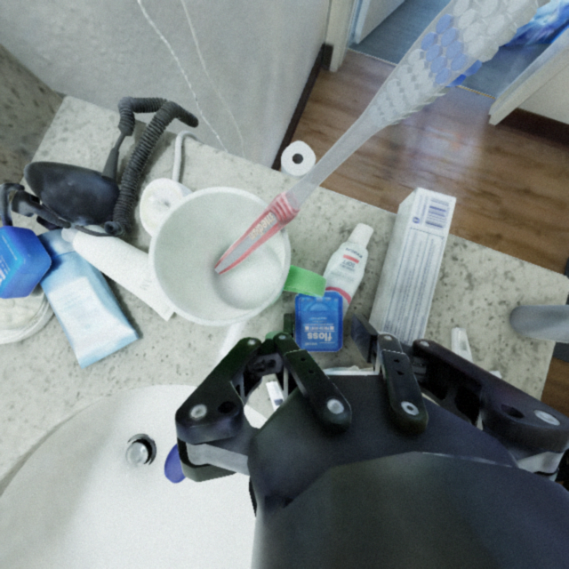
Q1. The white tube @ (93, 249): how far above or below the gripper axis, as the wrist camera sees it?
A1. 62 mm up.

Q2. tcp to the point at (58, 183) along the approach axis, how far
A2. 16 mm more.

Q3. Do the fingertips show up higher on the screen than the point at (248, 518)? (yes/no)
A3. Yes.

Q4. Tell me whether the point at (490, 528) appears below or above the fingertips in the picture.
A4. The point at (490, 528) appears below the fingertips in the picture.

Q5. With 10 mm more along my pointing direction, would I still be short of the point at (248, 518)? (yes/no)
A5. Yes

